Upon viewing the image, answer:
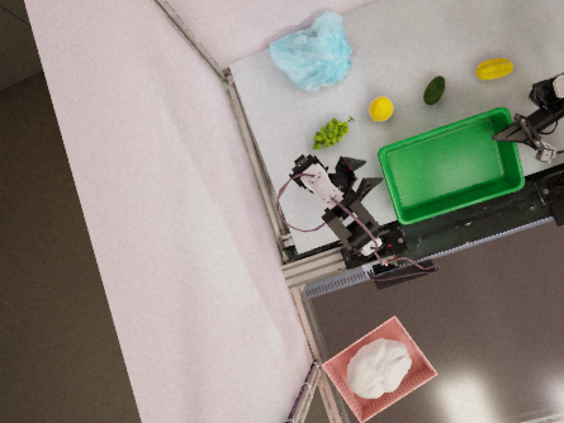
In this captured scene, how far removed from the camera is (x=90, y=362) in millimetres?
2403

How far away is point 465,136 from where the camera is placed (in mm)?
1321

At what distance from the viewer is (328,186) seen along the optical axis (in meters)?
1.05

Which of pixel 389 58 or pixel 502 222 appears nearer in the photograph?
pixel 502 222

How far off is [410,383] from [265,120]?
0.96m

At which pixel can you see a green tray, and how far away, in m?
[451,184], 1.364 m

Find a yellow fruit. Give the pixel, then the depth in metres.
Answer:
(501,70), 1.342 metres

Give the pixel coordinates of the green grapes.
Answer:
(328,138)

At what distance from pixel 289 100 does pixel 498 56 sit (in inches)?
26.68

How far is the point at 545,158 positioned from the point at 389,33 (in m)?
0.63

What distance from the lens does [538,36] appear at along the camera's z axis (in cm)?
137.4

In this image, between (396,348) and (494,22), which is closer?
(396,348)

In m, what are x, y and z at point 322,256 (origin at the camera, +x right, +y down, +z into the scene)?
(0.133, 0.148, 1.435)

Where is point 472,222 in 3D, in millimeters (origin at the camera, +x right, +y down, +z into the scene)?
(585, 33, 1355)

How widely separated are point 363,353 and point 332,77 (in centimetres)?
87.8

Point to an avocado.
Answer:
(431, 95)

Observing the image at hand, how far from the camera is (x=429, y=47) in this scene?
1434 millimetres

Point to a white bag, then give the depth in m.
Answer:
(373, 369), 1.263 m

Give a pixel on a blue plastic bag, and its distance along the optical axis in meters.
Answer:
(311, 48), 1.407 meters

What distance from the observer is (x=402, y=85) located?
143.9 centimetres

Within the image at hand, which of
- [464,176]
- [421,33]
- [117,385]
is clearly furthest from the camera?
[117,385]

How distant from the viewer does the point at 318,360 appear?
140.7cm

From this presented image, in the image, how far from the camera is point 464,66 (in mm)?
1407
